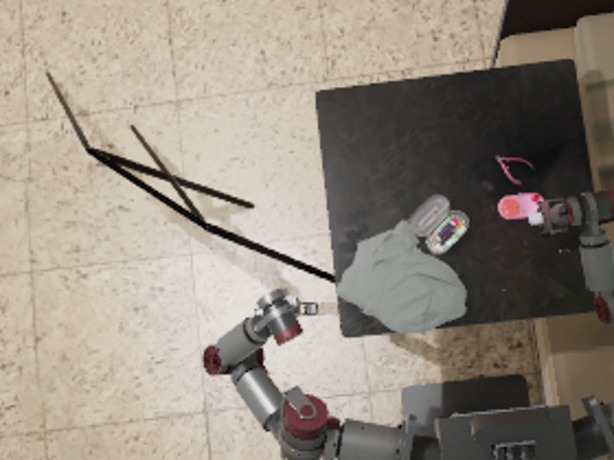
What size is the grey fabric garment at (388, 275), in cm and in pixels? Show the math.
Physical span ≈ 30.3 cm
Edges: (357, 243), (436, 325)
Span in pixels = √((436 - 357)² + (325 - 243)²) = 114 px
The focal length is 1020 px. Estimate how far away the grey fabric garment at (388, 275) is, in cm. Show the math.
Depth = focal length · physical span / span in pixels = 1020 · 30.3 / 114 = 271.1 cm
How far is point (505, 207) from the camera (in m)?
2.738
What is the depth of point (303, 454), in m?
2.176
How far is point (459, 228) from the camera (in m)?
2.719
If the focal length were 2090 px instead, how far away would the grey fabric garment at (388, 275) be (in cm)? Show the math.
Depth = focal length · physical span / span in pixels = 2090 · 30.3 / 114 = 555.5 cm
